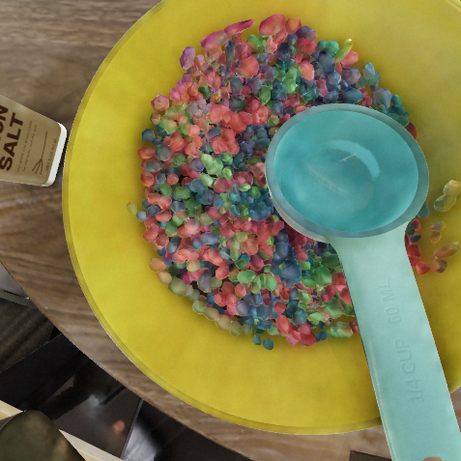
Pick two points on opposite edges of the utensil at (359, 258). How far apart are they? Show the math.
Physical span ~ 12.8 cm
Edge pixels: (336, 103), (388, 449)
Span in pixels = sqrt((388 - 336)**2 + (449 - 103)**2) = 350 px
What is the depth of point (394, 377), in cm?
9.5
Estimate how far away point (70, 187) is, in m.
0.118
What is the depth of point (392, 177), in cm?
12.9
